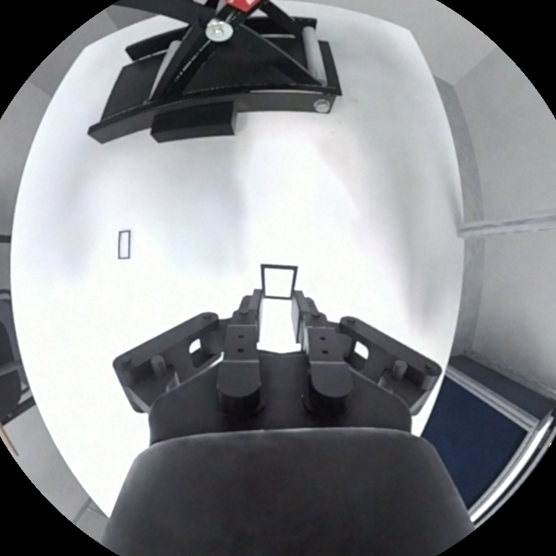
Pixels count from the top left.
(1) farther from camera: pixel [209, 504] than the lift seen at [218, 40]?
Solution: no
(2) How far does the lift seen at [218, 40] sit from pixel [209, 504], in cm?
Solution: 29.4 cm
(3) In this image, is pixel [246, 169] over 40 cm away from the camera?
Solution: no
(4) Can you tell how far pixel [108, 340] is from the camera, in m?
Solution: 0.259 m
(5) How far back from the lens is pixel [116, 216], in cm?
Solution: 24.8 cm
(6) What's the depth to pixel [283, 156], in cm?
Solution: 25.0 cm
